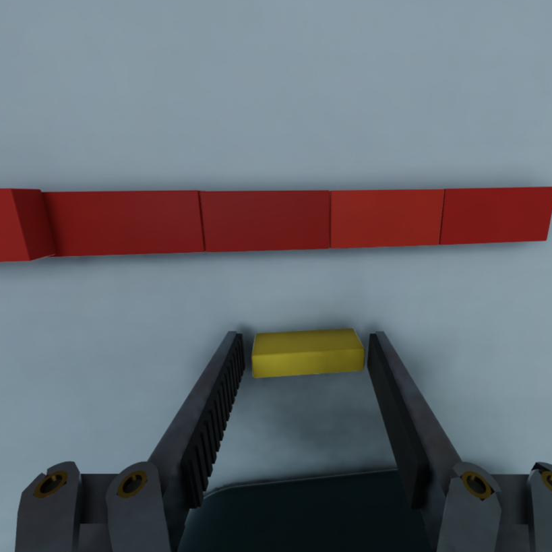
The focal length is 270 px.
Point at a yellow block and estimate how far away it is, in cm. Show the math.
Position in the image: (298, 344)
Edges: (251, 355), (365, 349)
Span in the image = √((365 - 251)² + (355 - 349)²) = 114 px
Real span ≈ 5.6 cm
Distance = focal length · real span / span in the image = 270 · 5.6 / 114 = 13.3 cm
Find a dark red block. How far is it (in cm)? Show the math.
Position in the image: (261, 209)
Edges: (202, 221), (329, 220)
Span in the image = √((329 - 202)² + (221 - 220)²) = 127 px
Real span ≈ 5.7 cm
Distance = focal length · real span / span in the image = 270 · 5.7 / 127 = 12.1 cm
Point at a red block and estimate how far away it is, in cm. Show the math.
Position in the image: (391, 210)
Edges: (329, 219), (441, 217)
Span in the image = √((441 - 329)² + (219 - 217)²) = 112 px
Real span ≈ 5.5 cm
Distance = focal length · real span / span in the image = 270 · 5.5 / 112 = 13.3 cm
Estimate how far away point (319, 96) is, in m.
0.12
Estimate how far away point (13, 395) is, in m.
0.14
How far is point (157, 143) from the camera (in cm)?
12.3
